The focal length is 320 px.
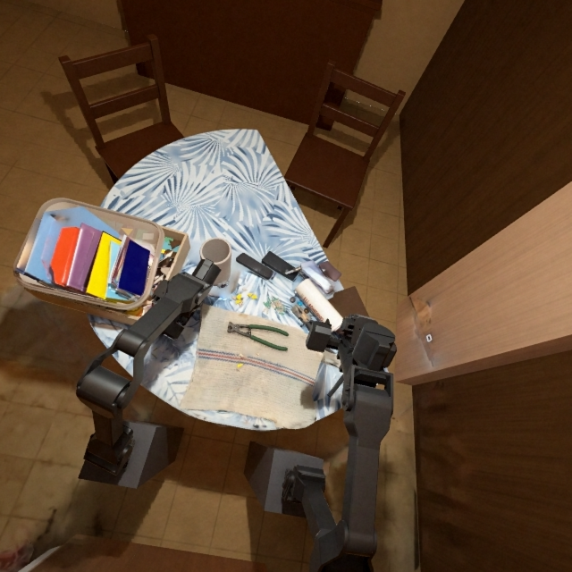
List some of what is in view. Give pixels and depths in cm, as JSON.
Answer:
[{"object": "chair", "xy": [141, 144], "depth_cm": 160.4}, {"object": "beige striped cloth", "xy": [214, 387], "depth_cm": 91.4}, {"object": "dark blue tile", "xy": [129, 273], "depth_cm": 81.2}]

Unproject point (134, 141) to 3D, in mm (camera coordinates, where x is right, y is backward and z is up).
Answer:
(-749, -1602, 714)

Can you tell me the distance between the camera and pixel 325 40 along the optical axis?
6.489 feet

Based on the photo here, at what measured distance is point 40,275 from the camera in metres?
0.781

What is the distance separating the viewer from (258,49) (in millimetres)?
2091

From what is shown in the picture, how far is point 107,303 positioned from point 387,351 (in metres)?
0.673

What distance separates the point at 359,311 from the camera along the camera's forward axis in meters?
1.094

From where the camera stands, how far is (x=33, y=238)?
806 millimetres

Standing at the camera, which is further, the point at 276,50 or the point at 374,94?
the point at 276,50

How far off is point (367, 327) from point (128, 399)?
0.425m

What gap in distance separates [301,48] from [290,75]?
0.616 feet

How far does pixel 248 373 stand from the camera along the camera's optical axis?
94.5 cm

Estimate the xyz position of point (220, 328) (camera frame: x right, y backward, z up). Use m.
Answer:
(-0.200, -0.984, -0.129)

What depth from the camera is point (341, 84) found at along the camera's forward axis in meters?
1.541

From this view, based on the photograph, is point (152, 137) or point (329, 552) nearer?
point (329, 552)

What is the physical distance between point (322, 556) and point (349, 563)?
1.99 inches

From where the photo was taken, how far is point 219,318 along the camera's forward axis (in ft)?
3.267

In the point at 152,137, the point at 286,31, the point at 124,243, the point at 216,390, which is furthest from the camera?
the point at 286,31
